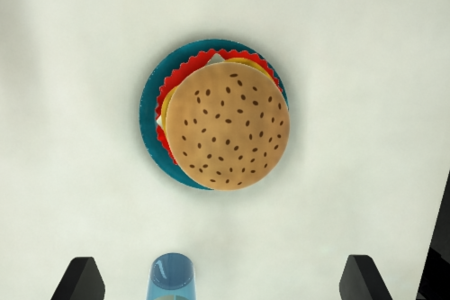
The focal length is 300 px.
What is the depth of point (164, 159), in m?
0.20
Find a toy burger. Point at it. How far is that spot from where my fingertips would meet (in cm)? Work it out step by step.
Where the fingertips would meet: at (222, 244), depth ≈ 11.7 cm
Toy burger: at (229, 141), depth ≈ 14.4 cm
Ahead = object depth - fingertip depth = 14.4 - 11.7 = 2.7 cm
Right of the fingertips ≈ 0.3 cm
Down from the fingertips ≈ -4.2 cm
Distance = √(ahead² + right² + down²) = √(2.7² + 0.3² + (-4.2)²) = 5.0 cm
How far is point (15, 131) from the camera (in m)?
0.19
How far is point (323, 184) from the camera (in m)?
0.24
